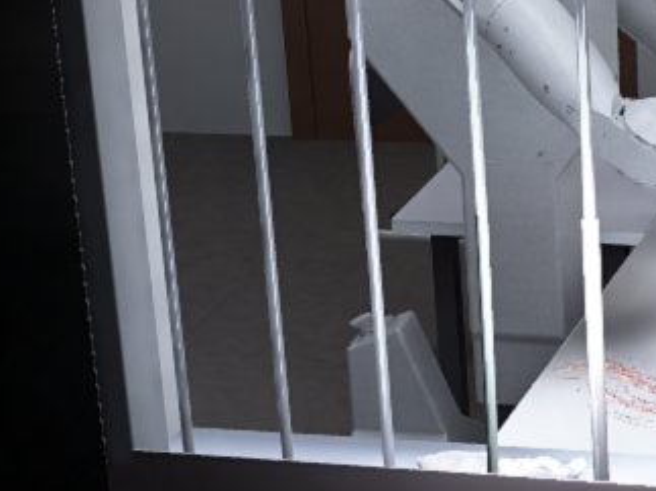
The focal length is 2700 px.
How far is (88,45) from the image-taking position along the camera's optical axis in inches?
119.51

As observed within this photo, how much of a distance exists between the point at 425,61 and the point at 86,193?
1145 mm

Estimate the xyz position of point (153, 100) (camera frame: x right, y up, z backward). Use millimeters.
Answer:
(-200, 167, -3117)

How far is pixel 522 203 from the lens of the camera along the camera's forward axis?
13.673 ft

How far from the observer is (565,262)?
13.802ft

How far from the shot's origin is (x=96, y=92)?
3.060 metres

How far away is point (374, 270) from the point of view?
3.096 meters

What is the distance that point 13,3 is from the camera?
3.046 metres

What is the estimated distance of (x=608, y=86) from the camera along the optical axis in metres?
3.698

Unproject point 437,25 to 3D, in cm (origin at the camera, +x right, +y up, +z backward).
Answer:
(16.7, 33.5, -411.1)

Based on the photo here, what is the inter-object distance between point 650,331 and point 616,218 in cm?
53.7

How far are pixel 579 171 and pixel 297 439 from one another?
1059 mm

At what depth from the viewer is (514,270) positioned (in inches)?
165.79

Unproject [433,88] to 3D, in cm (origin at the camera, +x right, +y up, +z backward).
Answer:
(16.2, 24.1, -414.9)

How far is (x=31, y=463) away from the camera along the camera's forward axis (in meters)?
3.253
